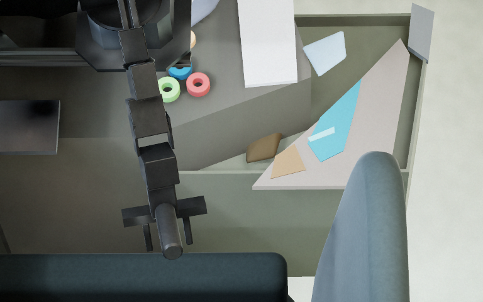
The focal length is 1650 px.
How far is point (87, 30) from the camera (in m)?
2.21
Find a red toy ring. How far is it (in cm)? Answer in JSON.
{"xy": [192, 78], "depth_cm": 244.7}
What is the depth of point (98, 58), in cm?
218.8
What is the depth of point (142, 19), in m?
2.13
